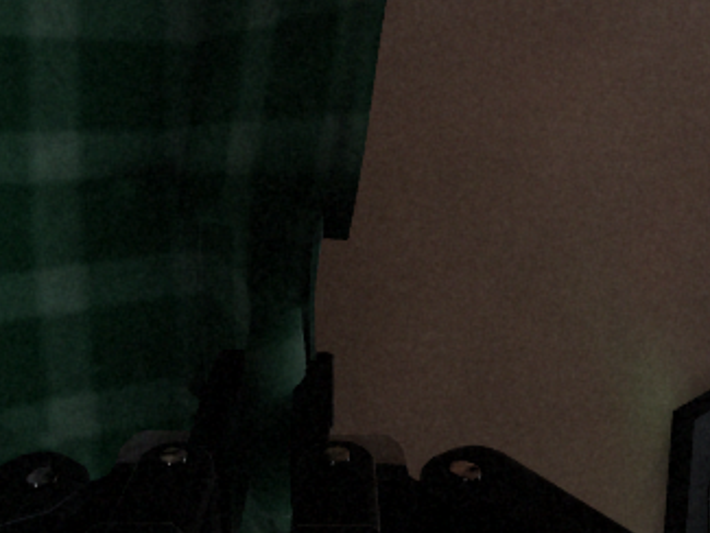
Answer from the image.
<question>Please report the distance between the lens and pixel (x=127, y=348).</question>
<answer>24.3 cm.</answer>
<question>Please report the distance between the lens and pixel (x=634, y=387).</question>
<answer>47.6 cm.</answer>
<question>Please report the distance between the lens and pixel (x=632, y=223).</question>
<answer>43.7 cm.</answer>
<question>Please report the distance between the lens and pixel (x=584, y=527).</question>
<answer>10.7 cm.</answer>
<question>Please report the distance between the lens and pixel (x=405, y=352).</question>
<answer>34.7 cm.</answer>
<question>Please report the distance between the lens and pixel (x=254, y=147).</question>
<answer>20.4 cm.</answer>
